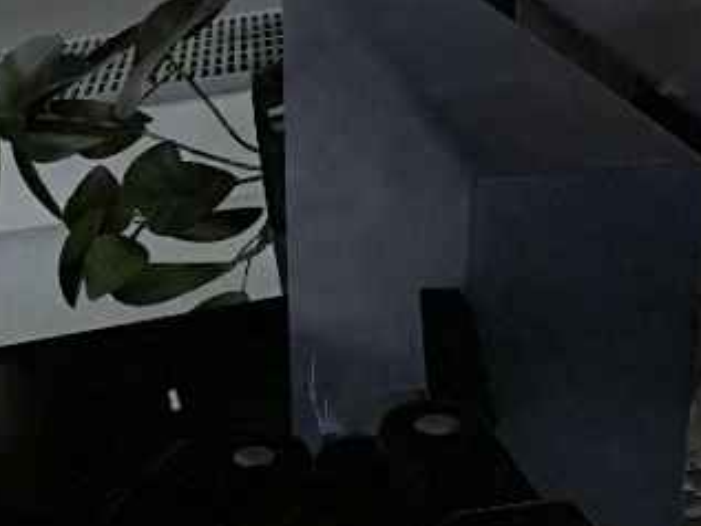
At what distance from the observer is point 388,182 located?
0.709 ft

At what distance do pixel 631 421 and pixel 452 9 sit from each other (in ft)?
0.396

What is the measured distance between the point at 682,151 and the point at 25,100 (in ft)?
3.083

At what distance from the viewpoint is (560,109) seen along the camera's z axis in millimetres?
180

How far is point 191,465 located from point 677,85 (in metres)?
0.175

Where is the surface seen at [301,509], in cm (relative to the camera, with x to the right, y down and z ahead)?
(-0.5, 2.3, 11.4)

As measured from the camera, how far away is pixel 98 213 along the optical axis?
98.0cm

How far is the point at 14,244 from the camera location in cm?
163.3

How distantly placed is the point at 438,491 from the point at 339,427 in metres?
0.025

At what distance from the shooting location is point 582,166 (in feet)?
0.503

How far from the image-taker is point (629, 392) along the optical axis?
0.164m

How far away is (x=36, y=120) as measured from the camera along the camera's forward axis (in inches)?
42.44

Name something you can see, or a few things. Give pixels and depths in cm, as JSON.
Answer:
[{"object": "potted plant", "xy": [25, 85], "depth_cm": 106.9}]

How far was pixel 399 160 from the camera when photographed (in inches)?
8.01

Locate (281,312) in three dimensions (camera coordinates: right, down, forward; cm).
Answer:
(-4.8, 3.5, 83.4)
